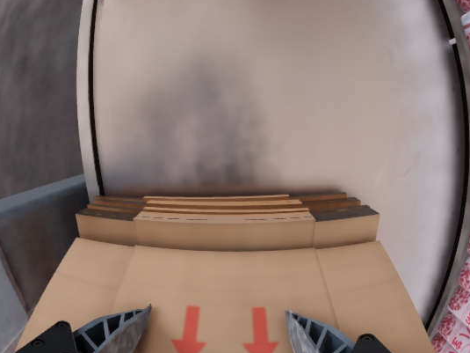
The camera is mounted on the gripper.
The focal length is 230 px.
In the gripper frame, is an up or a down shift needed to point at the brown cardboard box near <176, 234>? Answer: up
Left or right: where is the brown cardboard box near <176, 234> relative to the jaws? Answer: left
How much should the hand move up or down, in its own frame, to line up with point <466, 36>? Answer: 10.2 inches up
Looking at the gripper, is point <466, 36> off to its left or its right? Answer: right
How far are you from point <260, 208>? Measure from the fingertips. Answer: 3.8 inches
